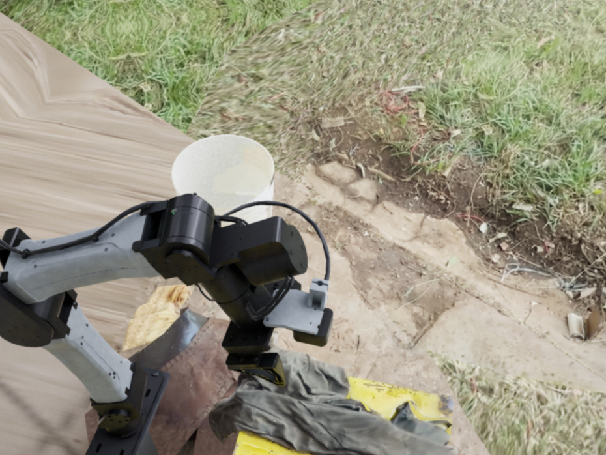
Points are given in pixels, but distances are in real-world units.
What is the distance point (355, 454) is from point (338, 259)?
48.50 inches

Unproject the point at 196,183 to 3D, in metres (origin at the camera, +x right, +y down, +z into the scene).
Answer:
(-0.361, -0.149, 2.154)

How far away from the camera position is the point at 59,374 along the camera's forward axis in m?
1.709

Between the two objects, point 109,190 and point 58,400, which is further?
point 109,190

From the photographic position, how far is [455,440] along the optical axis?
1841 millimetres

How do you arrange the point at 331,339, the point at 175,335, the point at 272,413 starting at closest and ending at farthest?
the point at 272,413
the point at 175,335
the point at 331,339

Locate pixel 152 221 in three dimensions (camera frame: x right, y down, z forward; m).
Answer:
(-0.165, -0.006, 0.696)

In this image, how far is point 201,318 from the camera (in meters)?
1.616

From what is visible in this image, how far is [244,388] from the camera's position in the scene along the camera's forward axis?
113.2cm

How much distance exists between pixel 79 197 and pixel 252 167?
74.9cm

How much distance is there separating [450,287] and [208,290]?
5.302ft

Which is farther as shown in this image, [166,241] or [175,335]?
[175,335]

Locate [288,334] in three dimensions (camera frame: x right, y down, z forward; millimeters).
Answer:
(-45, 346, 2058)

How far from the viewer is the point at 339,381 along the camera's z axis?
114.4 cm

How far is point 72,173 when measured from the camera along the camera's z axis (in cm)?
250.9

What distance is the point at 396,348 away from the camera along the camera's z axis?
2033 millimetres

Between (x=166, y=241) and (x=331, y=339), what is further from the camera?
(x=331, y=339)

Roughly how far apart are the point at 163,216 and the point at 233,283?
0.363ft

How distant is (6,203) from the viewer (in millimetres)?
2403

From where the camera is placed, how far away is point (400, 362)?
1.998 meters

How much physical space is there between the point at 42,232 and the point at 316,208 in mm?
1009

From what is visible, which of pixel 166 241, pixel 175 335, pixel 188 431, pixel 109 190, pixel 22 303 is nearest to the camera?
pixel 166 241

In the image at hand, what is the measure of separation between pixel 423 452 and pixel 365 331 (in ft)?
3.327
